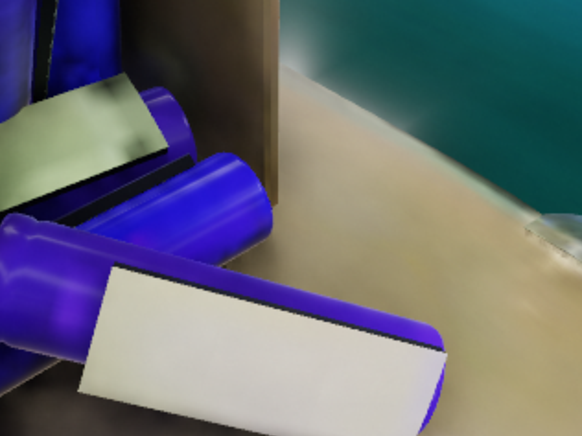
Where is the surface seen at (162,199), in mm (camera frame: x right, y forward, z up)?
(-22, 135, 3)

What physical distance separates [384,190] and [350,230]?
14 millimetres

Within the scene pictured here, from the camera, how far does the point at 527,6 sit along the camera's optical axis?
239mm

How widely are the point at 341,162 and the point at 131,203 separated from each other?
56mm

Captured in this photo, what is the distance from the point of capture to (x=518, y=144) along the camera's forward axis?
19.4 centimetres

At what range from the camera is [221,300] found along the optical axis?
105 millimetres

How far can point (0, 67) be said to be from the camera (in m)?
0.13

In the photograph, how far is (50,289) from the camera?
104 mm

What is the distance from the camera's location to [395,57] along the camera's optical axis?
220 mm

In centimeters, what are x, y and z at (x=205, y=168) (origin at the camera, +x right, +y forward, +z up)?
(-1.5, 14.1, 0.9)

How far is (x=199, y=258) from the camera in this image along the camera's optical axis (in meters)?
0.14

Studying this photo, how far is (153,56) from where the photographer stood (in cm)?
16.3

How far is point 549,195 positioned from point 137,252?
4.25 inches

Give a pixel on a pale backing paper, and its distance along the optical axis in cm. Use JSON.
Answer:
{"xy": [135, 328], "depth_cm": 10.3}
